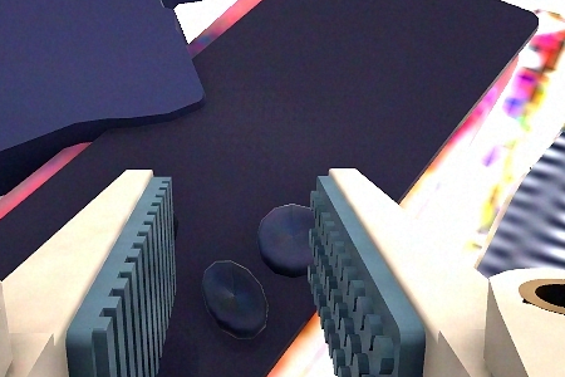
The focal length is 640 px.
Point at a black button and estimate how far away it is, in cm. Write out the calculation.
Position in the image: (225, 283)
Edge pixels: (208, 266), (260, 331)
Apparent size = √((260 - 208)² + (331 - 266)²) = 83 px
Actual size ≈ 1.6 cm
Distance from the camera = focal length · actual size / apparent size = 640 · 1.6 / 83 = 12.3 cm
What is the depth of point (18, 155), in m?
0.141
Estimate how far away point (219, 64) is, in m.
0.158
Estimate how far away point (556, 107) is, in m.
0.165
